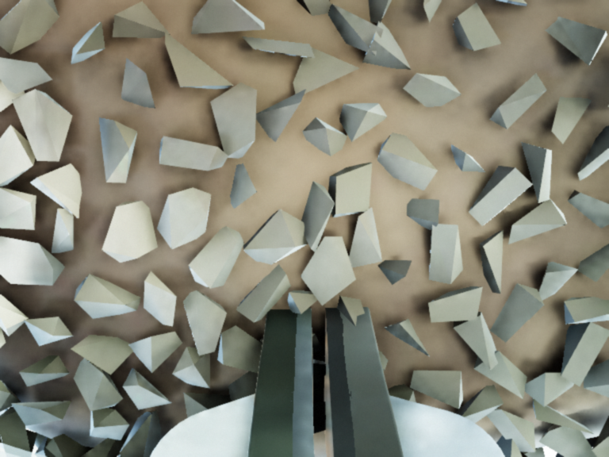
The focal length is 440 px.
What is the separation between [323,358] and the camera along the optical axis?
73 millimetres

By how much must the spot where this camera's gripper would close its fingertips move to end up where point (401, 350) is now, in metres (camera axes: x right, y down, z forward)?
(0.013, 0.001, -0.010)

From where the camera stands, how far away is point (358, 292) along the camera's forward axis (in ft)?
0.233

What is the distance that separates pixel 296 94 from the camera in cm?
6.0

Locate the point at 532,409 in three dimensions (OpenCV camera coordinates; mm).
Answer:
(39, 31, 76)

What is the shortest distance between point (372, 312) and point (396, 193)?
0.019m

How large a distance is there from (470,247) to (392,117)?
2.4 cm

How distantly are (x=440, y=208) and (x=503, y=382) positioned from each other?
30 millimetres

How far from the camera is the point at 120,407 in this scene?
7.7 cm

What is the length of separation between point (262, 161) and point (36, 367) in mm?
49

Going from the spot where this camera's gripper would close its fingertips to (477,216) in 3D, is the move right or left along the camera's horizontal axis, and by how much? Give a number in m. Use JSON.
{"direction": "right", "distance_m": 0.024}

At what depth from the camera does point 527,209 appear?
6.9 centimetres

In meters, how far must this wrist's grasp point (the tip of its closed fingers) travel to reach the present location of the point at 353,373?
0.025

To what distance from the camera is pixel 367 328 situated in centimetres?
6.6

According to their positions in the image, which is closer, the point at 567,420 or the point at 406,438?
the point at 406,438

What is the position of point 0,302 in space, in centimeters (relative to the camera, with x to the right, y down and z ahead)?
(-4.5, 1.1, 6.5)

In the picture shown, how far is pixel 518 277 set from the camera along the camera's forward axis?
7.1 centimetres

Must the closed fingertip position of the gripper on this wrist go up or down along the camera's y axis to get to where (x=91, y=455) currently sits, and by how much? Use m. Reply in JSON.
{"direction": "down", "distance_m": 0.020}

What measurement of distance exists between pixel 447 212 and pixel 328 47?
31 mm

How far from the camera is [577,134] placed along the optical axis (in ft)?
0.220

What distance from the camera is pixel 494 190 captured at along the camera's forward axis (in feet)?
0.217

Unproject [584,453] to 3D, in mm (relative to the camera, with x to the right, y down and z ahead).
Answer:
(49, 39, 77)

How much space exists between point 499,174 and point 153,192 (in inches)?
1.98
